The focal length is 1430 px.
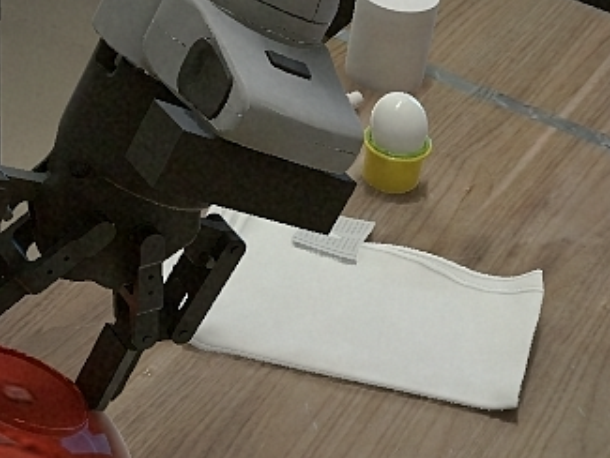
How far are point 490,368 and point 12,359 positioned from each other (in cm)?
39.5

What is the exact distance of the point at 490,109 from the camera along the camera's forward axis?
1.239 metres

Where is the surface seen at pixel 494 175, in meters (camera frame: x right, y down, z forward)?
(0.153, -0.043, 1.161)

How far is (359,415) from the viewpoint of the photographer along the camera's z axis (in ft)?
3.037

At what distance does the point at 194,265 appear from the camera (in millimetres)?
662

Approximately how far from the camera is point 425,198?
3.689 ft

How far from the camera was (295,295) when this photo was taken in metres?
1.002

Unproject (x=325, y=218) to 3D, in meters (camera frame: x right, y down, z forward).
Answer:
(0.008, -0.004, 0.577)

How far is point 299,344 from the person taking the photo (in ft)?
3.152

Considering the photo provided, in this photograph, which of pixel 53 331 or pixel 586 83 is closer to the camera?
pixel 53 331

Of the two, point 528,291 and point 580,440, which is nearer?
point 580,440

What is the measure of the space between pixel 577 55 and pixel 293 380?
1.751 feet

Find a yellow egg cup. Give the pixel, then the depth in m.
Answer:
(378, 167), 1.110 m

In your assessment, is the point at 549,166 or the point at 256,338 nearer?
the point at 256,338

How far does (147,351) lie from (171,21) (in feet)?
1.421

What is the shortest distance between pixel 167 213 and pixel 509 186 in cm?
57.5

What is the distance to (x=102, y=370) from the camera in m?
0.661

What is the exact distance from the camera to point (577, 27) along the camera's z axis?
1.374m

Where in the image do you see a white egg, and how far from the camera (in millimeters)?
(402, 130), 1086 millimeters

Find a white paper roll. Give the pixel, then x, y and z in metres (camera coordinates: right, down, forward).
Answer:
(383, 55), at (0.066, -0.146, 1.215)
